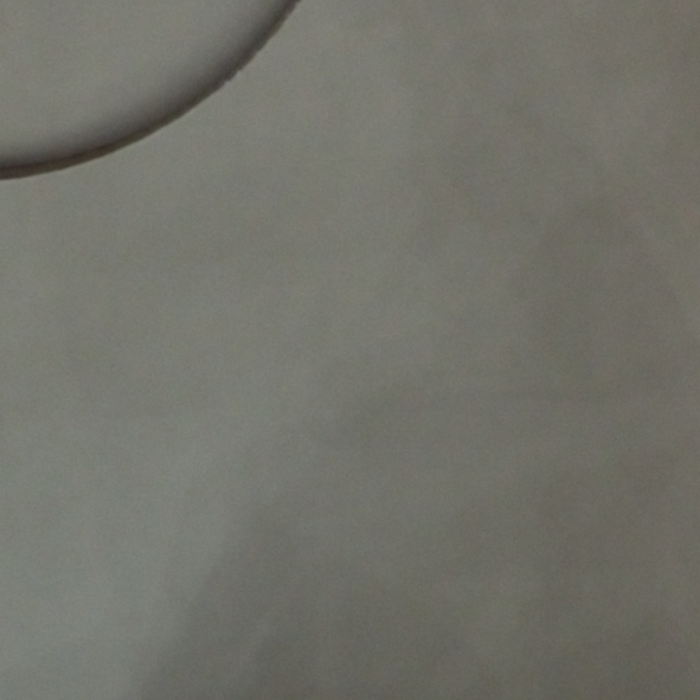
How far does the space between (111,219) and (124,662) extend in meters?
0.05

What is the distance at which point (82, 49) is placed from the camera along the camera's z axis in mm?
112

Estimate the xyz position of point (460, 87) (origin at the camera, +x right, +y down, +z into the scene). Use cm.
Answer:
(0.9, -2.2, 10.5)

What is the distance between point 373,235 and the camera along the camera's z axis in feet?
0.36

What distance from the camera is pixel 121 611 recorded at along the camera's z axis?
5.11 inches

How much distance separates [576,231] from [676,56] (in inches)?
0.66

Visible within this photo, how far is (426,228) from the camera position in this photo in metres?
0.11

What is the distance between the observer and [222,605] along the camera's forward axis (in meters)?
0.13

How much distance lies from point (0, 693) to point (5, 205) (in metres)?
0.05

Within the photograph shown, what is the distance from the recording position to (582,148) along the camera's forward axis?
106 millimetres

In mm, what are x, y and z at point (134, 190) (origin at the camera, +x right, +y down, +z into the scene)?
(-19, -14, 113)

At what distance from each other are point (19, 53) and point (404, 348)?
0.138 ft

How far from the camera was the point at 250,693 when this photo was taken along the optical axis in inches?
5.18

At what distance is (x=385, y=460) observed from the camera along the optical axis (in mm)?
119

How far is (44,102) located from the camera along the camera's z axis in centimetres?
11.4

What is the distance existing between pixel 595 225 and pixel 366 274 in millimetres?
20

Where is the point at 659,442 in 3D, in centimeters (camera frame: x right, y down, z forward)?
(2.7, 0.8, 11.5)

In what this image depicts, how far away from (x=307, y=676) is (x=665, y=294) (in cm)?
5.2
